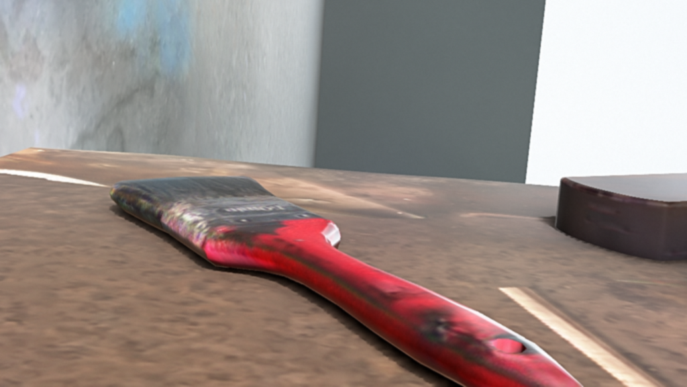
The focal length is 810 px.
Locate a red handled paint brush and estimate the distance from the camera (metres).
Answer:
(426, 327), 0.182 metres

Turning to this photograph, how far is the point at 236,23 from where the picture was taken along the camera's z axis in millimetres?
1320

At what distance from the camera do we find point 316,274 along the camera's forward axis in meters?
0.225

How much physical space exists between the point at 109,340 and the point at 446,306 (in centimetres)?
8.1

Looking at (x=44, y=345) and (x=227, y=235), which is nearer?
(x=44, y=345)

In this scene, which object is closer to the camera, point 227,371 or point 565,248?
point 227,371

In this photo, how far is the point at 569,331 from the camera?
0.220 metres

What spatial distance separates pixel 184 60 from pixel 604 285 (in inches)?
29.53

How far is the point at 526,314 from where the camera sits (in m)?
0.232

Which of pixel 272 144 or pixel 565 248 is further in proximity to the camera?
pixel 272 144

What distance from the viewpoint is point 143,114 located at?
0.818 metres

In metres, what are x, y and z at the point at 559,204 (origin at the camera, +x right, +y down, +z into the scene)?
(0.092, 0.005, 0.342)

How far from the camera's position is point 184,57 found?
3.073 ft

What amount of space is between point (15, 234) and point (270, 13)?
4.845 feet

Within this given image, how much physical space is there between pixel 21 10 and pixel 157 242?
0.323 meters

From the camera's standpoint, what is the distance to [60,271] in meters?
0.243

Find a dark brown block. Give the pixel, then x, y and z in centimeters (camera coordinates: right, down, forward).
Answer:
[645,226], at (11.3, 1.2, 30.1)

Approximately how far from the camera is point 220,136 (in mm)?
1253

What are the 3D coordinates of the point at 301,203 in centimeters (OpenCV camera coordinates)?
(-1.9, 0.5, 36.1)
